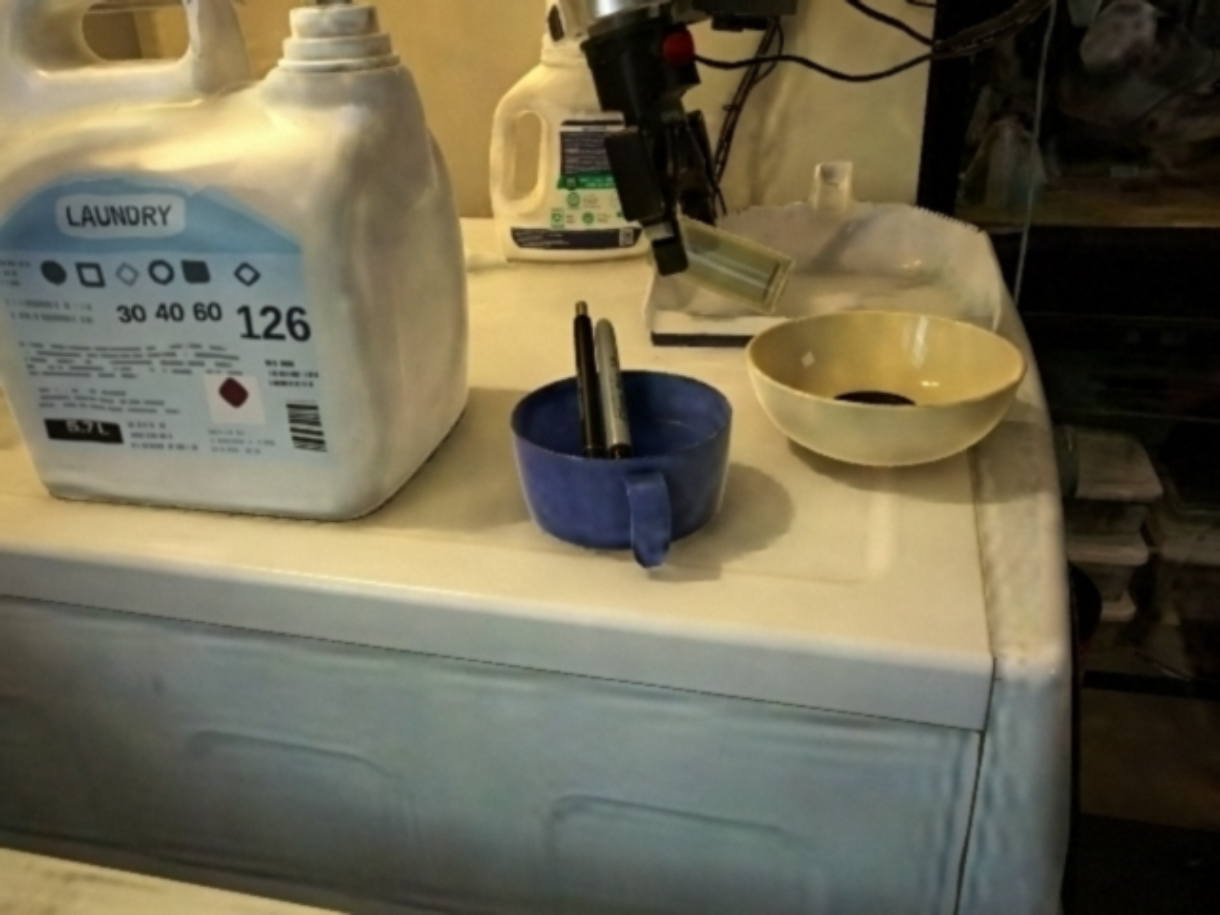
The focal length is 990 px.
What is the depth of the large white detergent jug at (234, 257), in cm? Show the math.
Real size ≈ 24.8 cm
Opposite edges: (234, 10), (234, 514)
Size in pixels = 514 - 10 = 504 px
Distance = focal length · real size / size in pixels = 990 · 24.8 / 504 = 48.7 cm
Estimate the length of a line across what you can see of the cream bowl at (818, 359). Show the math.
Real size ≈ 12.7 cm
Opposite edges: (753, 387), (1017, 387)
Size in pixels = 1017 - 753 = 264 px
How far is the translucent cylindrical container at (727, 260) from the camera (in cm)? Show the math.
Real size ≈ 4.4 cm
Opposite edges: (714, 293), (737, 236)
Size in pixels = √((737 - 714)² + (293 - 236)²) = 61 px
Distance = focal length · real size / size in pixels = 990 · 4.4 / 61 = 71.4 cm
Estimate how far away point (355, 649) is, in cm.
45.5
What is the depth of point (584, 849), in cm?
47.7
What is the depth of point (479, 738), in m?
0.460
